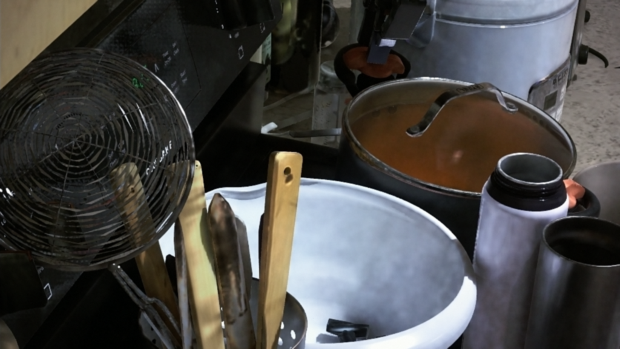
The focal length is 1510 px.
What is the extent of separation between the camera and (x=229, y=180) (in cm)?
164.0

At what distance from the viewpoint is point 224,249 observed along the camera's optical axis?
1.078 metres

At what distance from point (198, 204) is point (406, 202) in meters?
0.338

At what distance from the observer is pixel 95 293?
129.4 centimetres

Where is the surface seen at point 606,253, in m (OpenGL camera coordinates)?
(0.246, -0.066, -1.251)

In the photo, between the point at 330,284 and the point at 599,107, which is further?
the point at 599,107

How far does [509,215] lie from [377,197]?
17.8cm

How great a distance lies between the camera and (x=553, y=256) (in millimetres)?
1194

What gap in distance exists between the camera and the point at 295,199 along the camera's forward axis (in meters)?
1.095

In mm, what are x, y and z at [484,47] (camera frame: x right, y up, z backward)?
(193, 140, -1670)

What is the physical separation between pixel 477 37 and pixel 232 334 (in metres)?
0.670

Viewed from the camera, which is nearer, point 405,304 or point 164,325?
point 164,325

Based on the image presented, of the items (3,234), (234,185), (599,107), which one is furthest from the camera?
(599,107)

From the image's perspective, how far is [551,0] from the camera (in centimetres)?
167.5

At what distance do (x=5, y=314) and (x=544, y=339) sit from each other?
445 millimetres

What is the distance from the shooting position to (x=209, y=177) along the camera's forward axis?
1560 mm

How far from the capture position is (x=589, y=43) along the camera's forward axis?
215.0 centimetres

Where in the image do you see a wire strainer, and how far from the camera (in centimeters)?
(174, 216), 104.9 centimeters

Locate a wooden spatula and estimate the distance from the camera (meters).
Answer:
[273,283], 1.093 meters
